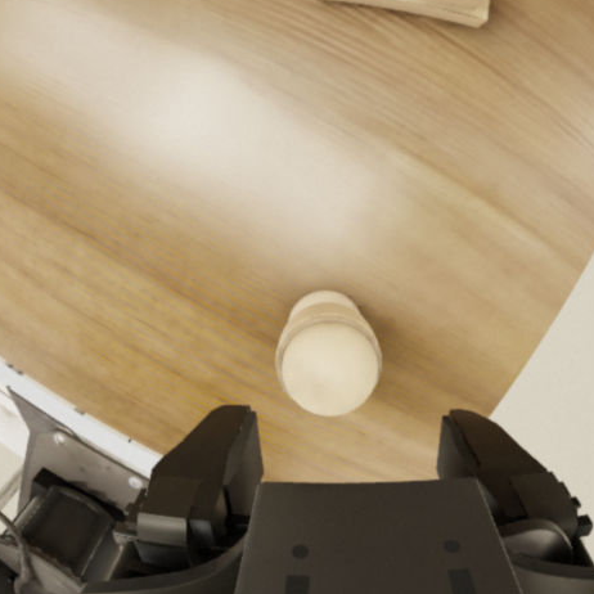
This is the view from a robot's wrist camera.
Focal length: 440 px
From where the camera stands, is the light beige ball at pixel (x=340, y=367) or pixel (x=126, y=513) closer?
pixel (x=126, y=513)

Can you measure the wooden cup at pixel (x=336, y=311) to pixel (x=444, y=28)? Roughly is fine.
0.17 metres

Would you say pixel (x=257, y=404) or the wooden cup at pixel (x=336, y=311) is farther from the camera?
pixel (x=257, y=404)

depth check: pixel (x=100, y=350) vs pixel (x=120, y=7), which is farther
pixel (x=100, y=350)

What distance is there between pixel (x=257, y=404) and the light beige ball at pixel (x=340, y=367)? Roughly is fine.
0.11 metres

